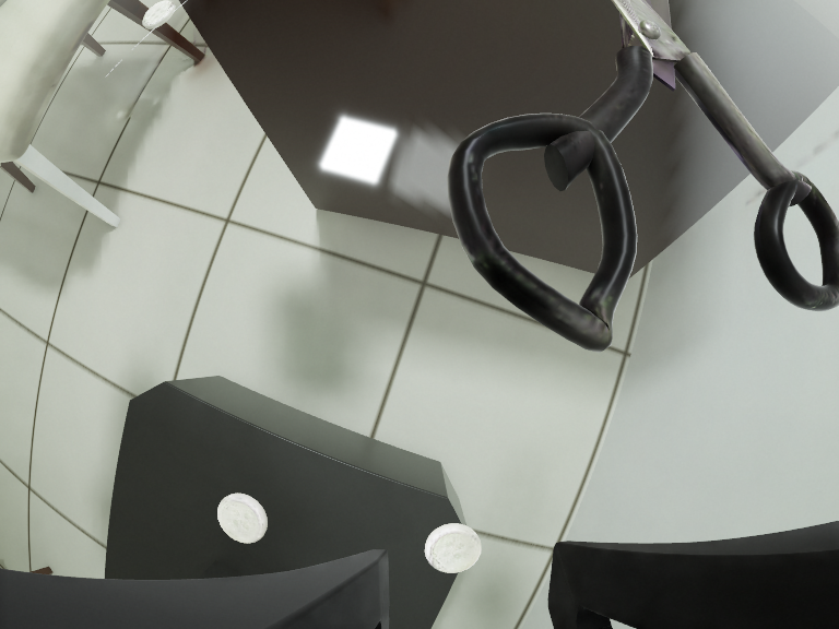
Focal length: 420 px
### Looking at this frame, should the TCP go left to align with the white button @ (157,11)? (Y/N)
Y.

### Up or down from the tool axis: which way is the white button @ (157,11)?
Up.

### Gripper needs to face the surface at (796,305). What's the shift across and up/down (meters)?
Right: 0.086 meters, up: 0.050 meters.

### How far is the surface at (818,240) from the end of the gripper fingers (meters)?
Approx. 0.127 meters.

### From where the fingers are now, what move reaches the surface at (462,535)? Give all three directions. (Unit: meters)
Left: 0.001 meters, up: 0.005 meters, forward: 0.010 meters.

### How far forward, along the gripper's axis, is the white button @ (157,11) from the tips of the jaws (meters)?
Approx. 0.009 meters.

